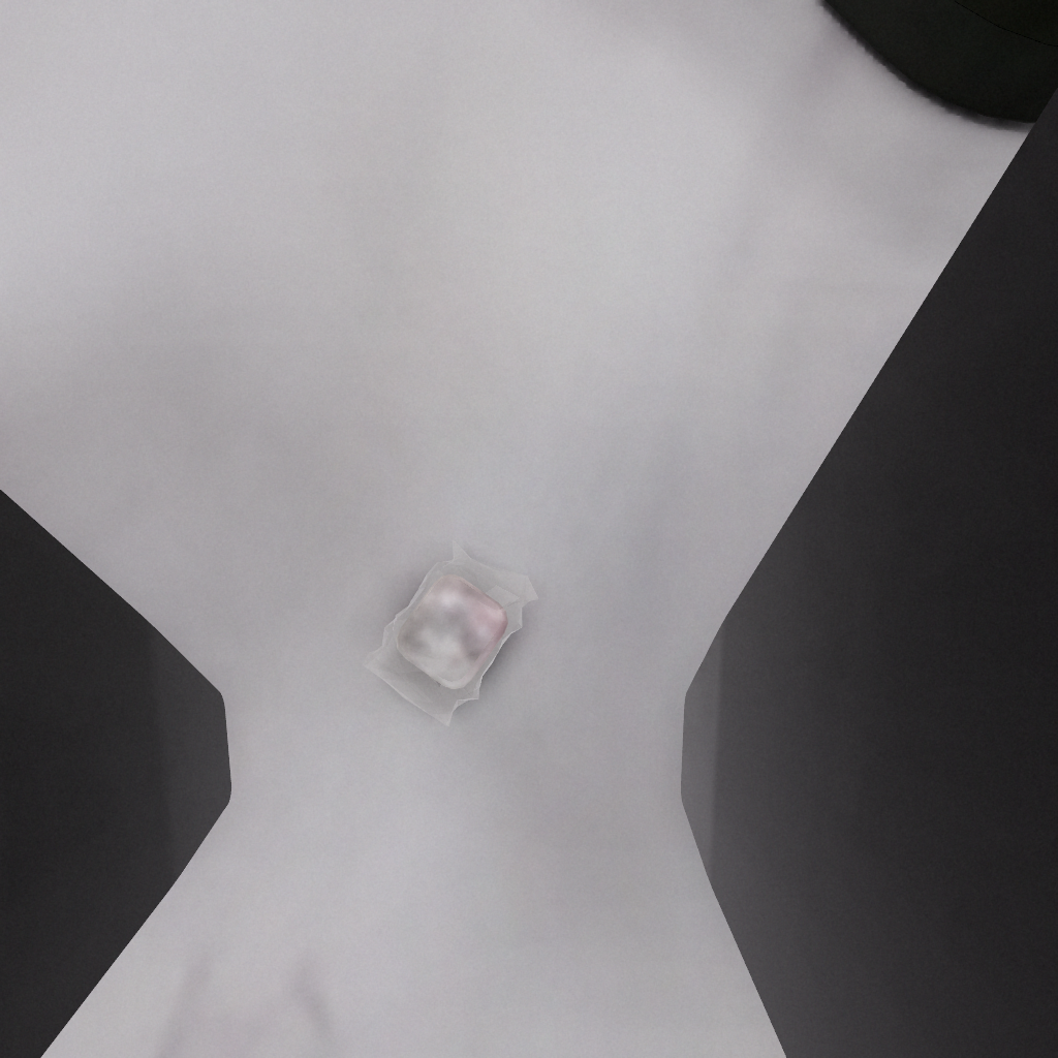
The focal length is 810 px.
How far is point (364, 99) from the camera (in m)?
0.162
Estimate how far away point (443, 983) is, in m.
0.118
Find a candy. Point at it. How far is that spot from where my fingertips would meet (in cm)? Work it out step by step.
Where the fingertips would meet: at (455, 741), depth: about 8.3 cm
Candy: at (438, 635), depth: about 12.4 cm
Forward = object depth - fingertip depth = 12.4 - 8.3 = 4.1 cm
Right of the fingertips: about -0.6 cm
Down from the fingertips: about -0.5 cm
Total distance = sqrt(forward^2 + right^2 + down^2) = sqrt(4.1^2 + (-0.6)^2 + (-0.5)^2) = 4.2 cm
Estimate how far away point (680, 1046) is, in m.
0.116
